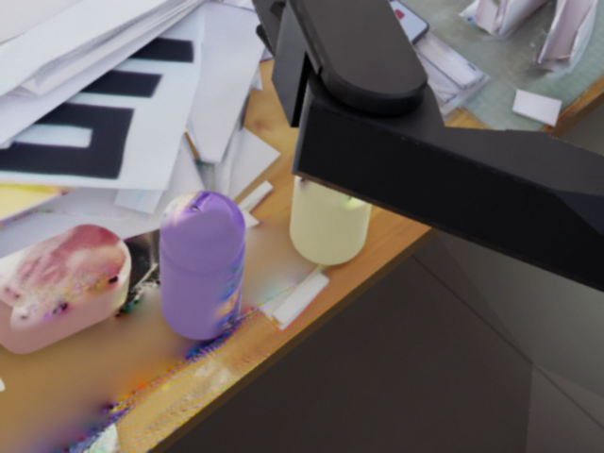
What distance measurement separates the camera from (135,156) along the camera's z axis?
64.64 inches

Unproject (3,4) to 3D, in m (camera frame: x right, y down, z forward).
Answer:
(-0.307, -0.228, 1.719)

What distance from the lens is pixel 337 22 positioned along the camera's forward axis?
132.8cm

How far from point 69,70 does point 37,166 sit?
0.102 m

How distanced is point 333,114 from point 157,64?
0.495 m

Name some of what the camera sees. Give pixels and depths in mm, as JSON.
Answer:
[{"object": "purple container", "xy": [203, 241], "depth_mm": 1456}, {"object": "white foam structure", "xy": [578, 11], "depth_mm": 1828}, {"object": "small white strip", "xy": [298, 297], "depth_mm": 1609}]

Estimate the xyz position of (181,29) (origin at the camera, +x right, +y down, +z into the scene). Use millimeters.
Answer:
(-126, -206, 1755)

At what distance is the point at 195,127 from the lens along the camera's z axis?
1703 mm

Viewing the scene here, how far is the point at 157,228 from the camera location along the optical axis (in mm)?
1630

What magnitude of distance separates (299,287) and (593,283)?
0.422m

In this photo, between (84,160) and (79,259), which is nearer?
(79,259)

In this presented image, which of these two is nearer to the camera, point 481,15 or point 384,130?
point 384,130

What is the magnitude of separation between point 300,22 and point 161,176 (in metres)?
0.344

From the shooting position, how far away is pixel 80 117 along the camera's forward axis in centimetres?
166.5

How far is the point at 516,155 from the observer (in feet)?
4.110

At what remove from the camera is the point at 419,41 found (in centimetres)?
176.8

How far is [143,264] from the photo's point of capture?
1606 mm

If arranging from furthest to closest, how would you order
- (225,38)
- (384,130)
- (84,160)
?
(225,38)
(84,160)
(384,130)
